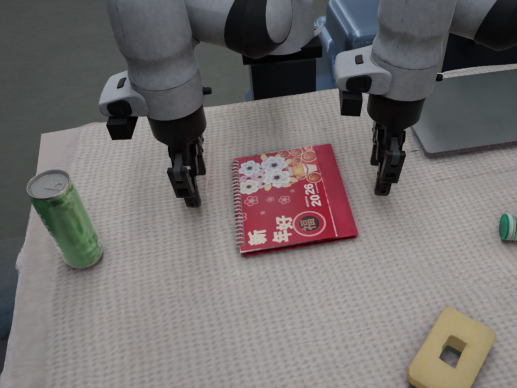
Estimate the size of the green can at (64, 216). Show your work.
Physical size ≈ 14.9 cm
Endpoints: (42, 171), (89, 266)
Size in pixels = √((89 - 42)² + (266 - 171)²) = 106 px
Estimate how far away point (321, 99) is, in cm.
102.4
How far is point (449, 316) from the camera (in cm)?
65.3
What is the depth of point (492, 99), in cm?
99.5
